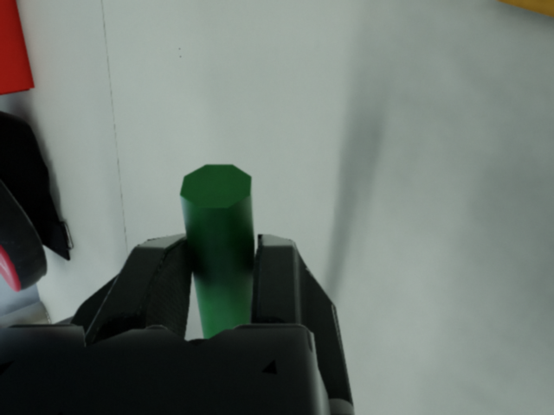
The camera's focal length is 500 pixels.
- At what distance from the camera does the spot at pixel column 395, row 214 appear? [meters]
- 0.171 meters
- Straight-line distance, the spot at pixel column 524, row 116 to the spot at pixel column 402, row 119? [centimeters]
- 3.8 centimeters
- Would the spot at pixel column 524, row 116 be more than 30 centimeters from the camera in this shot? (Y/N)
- N
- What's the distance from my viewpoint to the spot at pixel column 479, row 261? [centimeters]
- 15.0 centimeters
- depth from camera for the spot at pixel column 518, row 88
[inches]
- 5.0 inches
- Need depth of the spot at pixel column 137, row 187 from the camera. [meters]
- 0.350 meters
